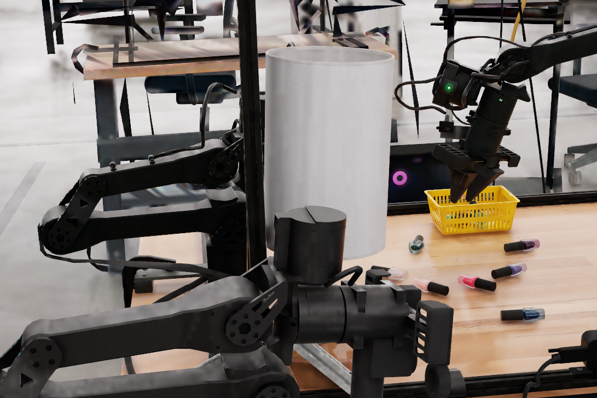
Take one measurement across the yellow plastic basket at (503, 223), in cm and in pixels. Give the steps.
Actual size ≈ 15.9 cm
Edges: (430, 213), (515, 207)
Size in pixels = √((515 - 430)² + (213 - 207)²) = 85 px
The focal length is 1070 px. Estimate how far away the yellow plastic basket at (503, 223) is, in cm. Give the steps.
Distance from the camera = focal length · actual size / size in pixels = 1070 · 15.9 / 85 = 200.2 cm
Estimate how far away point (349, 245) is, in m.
1.287
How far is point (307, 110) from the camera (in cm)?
124.1
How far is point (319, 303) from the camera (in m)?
1.015
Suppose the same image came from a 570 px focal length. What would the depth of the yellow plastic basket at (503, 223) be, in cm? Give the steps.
Distance from the camera = focal length · actual size / size in pixels = 570 · 15.9 / 85 = 106.6 cm
